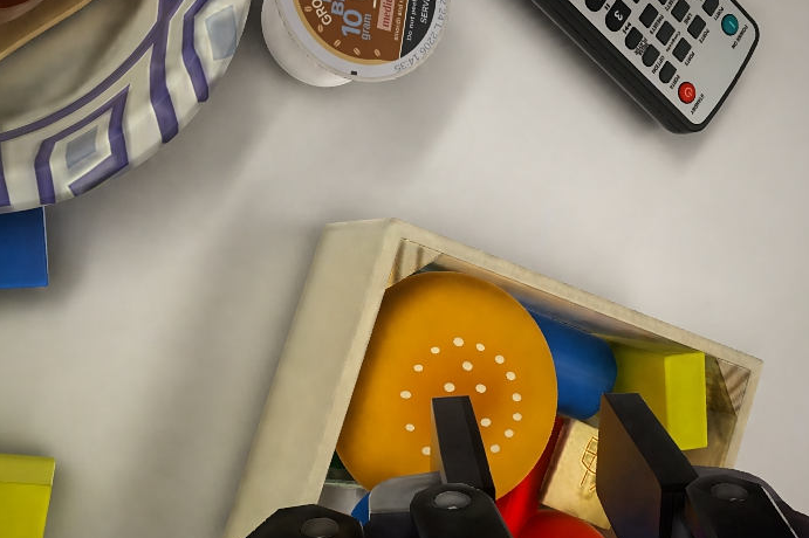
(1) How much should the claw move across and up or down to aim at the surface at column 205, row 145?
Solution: Left by 3.1 in; up by 1.6 in
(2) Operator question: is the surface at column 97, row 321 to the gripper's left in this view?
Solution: Yep
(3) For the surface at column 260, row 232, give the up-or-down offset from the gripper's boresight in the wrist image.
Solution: Up by 0.5 in
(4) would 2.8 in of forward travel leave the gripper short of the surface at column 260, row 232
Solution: Yep
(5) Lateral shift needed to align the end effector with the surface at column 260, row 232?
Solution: Left by 2.5 in
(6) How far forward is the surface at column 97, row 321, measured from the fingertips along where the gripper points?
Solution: 4.0 in
